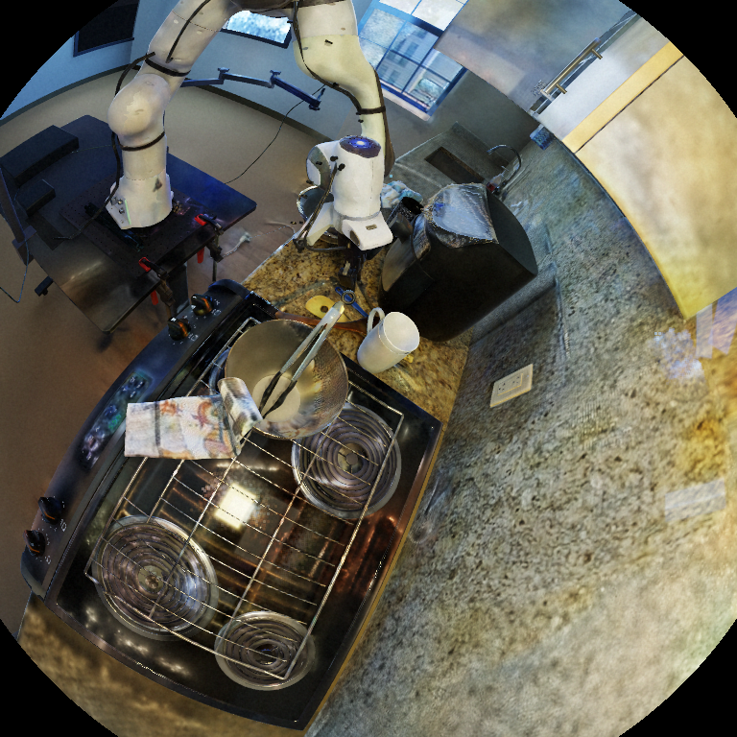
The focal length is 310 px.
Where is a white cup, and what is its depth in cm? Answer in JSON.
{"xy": [395, 333], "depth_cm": 67.6}
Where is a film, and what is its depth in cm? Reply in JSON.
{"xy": [469, 223], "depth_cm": 56.3}
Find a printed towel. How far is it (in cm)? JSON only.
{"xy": [181, 431], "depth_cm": 44.5}
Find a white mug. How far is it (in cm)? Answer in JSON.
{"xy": [372, 354], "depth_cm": 63.7}
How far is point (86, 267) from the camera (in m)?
0.508
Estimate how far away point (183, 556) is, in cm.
37.6
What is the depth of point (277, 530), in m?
0.459
